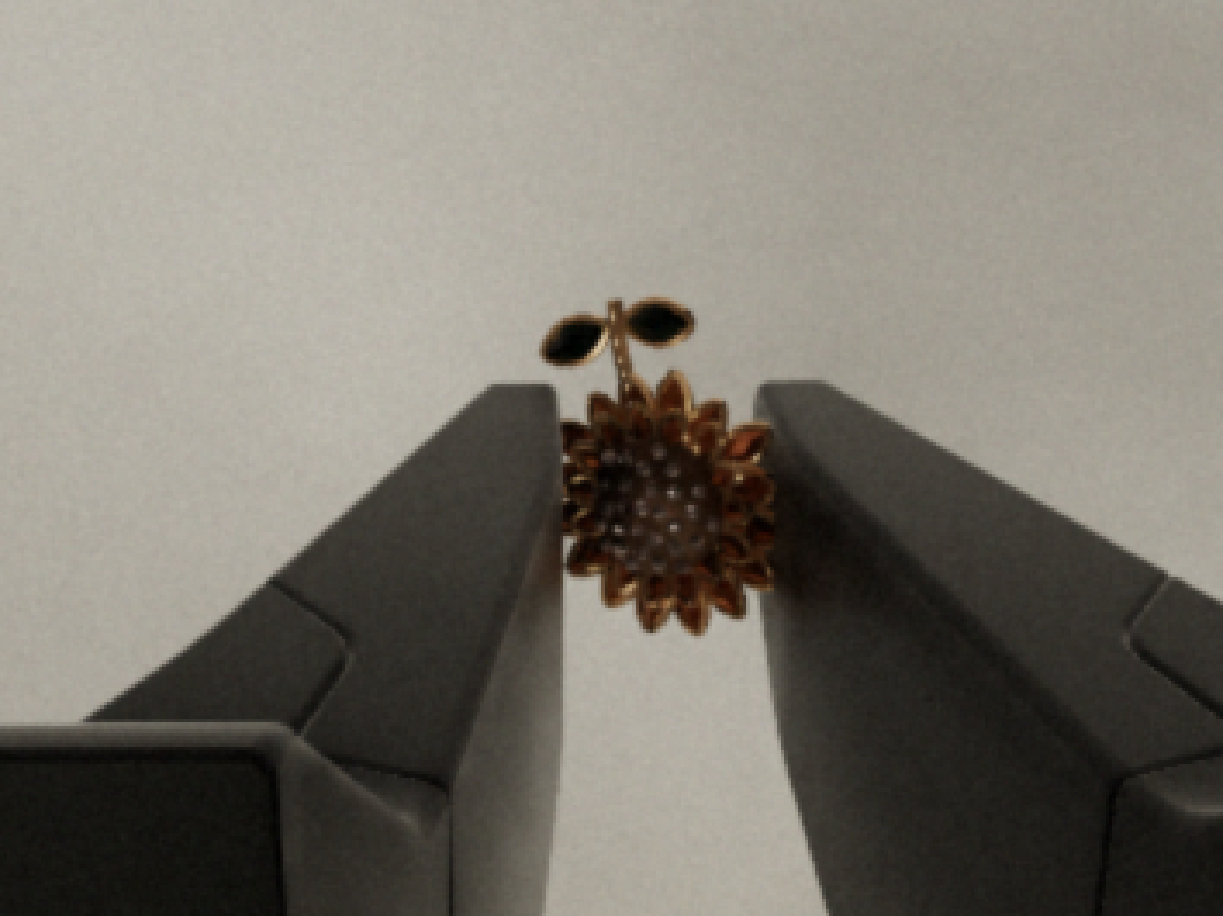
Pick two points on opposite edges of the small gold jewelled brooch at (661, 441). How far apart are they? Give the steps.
Physical span: about 1.9 cm
Endpoints: (645, 297), (682, 625)
Span in pixels = sqrt((682 - 645)^2 + (625 - 297)^2) = 330 px
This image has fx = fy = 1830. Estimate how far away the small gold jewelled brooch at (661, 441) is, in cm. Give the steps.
Depth = focal length * physical span / span in pixels = 1830 * 1.9 / 330 = 10.5 cm
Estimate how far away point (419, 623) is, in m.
0.072
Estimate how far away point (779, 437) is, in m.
0.099
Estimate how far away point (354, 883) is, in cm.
4.4
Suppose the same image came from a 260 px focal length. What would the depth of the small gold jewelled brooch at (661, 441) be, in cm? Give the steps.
Depth = focal length * physical span / span in pixels = 260 * 1.9 / 330 = 1.5 cm
